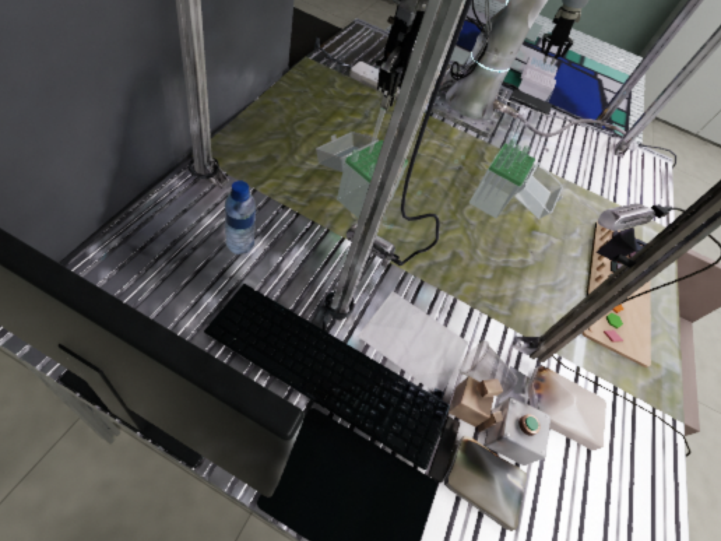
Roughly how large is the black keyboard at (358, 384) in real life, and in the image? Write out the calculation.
Actual span ≈ 43.7 cm
Opposite edges: (228, 303), (439, 435)
Apparent span = √((439 - 228)² + (435 - 303)²) = 249 px
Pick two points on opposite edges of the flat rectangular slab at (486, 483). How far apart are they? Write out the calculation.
Actual span ≈ 9.4 cm
Opposite edges: (473, 506), (503, 458)
Apparent span = √((503 - 473)² + (506 - 458)²) = 57 px
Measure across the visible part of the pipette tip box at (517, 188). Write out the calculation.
Actual span ≈ 18.4 cm
Opposite edges: (486, 171), (553, 209)
Apparent span = √((553 - 486)² + (209 - 171)²) = 77 px
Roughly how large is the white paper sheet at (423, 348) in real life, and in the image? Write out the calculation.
Actual span ≈ 18.4 cm
Opposite edges: (374, 314), (453, 369)
Apparent span = √((453 - 374)² + (369 - 314)²) = 96 px
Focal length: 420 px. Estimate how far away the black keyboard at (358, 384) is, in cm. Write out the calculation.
Depth = focal length · actual span / apparent span = 420 · 43.7 / 249 = 73.7 cm
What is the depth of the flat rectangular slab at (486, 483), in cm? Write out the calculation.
Depth = focal length · actual span / apparent span = 420 · 9.4 / 57 = 69.3 cm
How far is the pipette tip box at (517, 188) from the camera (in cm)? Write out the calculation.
Depth = focal length · actual span / apparent span = 420 · 18.4 / 77 = 100.4 cm
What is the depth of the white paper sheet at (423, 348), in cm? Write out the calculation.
Depth = focal length · actual span / apparent span = 420 · 18.4 / 96 = 80.5 cm
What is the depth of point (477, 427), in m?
0.769
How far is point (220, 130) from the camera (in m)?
1.093
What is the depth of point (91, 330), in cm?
34.9
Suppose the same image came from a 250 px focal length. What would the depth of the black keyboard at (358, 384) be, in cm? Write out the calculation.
Depth = focal length · actual span / apparent span = 250 · 43.7 / 249 = 43.9 cm
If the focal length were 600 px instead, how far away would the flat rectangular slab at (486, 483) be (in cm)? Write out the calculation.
Depth = focal length · actual span / apparent span = 600 · 9.4 / 57 = 98.9 cm
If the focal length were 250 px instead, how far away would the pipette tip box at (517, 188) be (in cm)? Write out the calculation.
Depth = focal length · actual span / apparent span = 250 · 18.4 / 77 = 59.7 cm
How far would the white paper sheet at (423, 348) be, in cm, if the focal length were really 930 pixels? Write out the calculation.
Depth = focal length · actual span / apparent span = 930 · 18.4 / 96 = 178.2 cm
